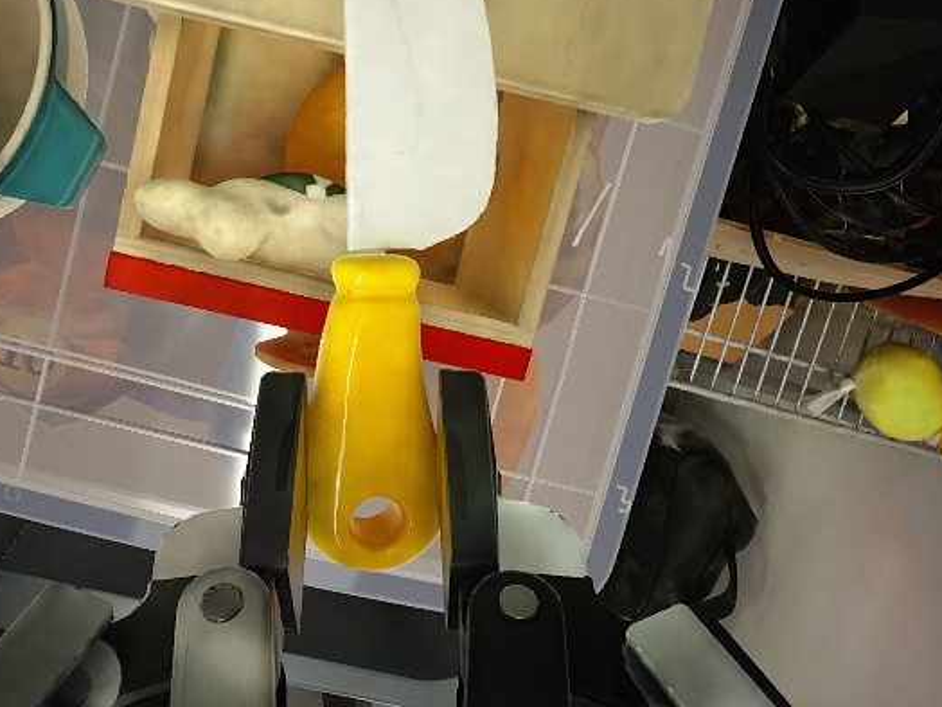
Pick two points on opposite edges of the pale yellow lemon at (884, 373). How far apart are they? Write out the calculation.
Physical span ≈ 6.8 cm
Edge pixels: (871, 422), (893, 342)
Span in pixels = √((893 - 871)² + (422 - 342)²) = 83 px
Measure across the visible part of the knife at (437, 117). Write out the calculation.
Physical span ≈ 2.6 cm
Edge pixels: (345, 119), (497, 117)
Span in pixels = √((497 - 345)² + (119 - 117)²) = 152 px
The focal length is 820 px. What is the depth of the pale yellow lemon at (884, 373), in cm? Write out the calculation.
Depth = focal length · physical span / span in pixels = 820 · 6.8 / 83 = 67.2 cm
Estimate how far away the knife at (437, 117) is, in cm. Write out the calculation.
Depth = focal length · physical span / span in pixels = 820 · 2.6 / 152 = 14.0 cm
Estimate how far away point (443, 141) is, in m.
0.139
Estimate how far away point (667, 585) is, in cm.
111.3
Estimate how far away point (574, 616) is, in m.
0.107
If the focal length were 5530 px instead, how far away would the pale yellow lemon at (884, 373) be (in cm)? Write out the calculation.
Depth = focal length · physical span / span in pixels = 5530 · 6.8 / 83 = 453.1 cm
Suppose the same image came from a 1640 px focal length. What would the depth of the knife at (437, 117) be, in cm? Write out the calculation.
Depth = focal length · physical span / span in pixels = 1640 · 2.6 / 152 = 28.1 cm
